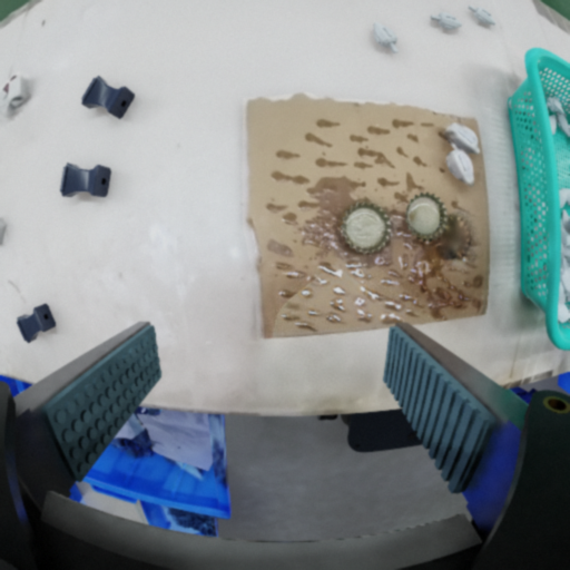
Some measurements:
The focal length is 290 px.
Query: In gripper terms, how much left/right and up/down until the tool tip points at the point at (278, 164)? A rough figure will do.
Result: right by 0 centimetres, then up by 8 centimetres
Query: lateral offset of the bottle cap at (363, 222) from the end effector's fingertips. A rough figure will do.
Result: right by 5 centimetres
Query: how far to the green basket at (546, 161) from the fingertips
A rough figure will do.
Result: 19 centimetres
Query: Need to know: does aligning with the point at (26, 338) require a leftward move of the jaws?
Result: yep
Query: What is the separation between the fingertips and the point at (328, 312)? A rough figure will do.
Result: 7 centimetres
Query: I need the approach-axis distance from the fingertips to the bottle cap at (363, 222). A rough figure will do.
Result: 6 centimetres
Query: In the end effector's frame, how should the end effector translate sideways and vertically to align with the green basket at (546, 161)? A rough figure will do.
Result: right by 17 centimetres, then up by 10 centimetres
